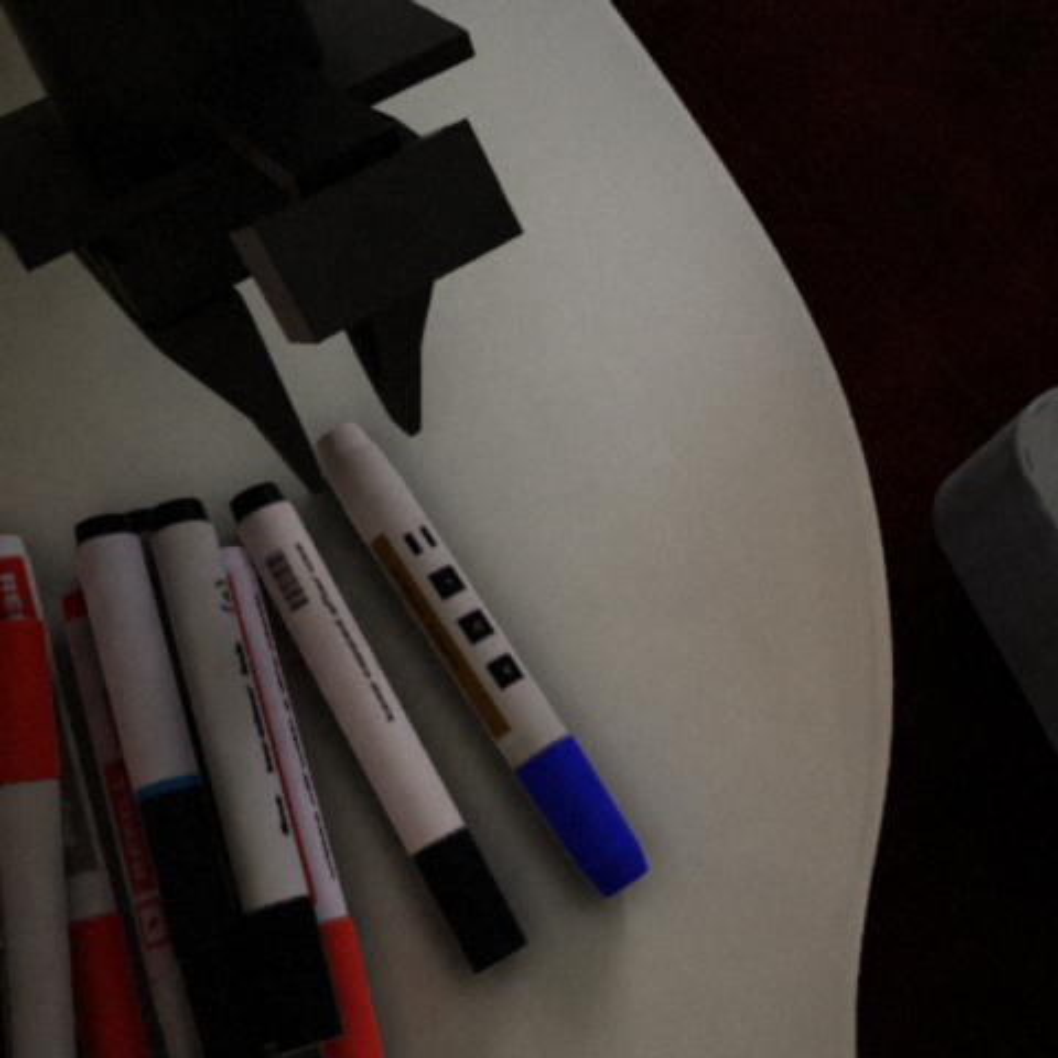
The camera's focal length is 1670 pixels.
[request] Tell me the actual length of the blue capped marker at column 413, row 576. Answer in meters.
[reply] Approximately 0.102 metres.
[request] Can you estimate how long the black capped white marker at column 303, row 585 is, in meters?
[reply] About 0.104 metres, I think.
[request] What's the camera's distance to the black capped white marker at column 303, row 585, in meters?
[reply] 0.432 metres from the camera.
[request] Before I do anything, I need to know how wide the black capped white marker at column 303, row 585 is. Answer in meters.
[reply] Just about 0.016 metres.
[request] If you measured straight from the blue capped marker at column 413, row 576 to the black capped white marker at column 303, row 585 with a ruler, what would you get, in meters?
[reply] Around 0.028 metres, point to point.
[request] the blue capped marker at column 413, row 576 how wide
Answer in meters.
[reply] Maybe 0.018 metres.
